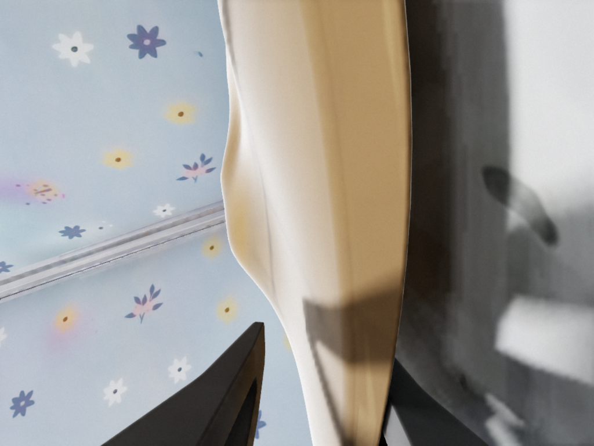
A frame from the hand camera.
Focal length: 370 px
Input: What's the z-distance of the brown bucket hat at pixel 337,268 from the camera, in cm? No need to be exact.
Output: 6 centimeters
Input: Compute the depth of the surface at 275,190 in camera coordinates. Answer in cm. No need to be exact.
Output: 11 centimeters
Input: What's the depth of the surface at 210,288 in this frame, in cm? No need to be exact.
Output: 63 centimeters
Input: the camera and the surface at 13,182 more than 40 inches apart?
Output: no
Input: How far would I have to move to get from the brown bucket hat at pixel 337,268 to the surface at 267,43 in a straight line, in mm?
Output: 43 millimeters
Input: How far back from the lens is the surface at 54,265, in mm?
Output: 650 millimeters
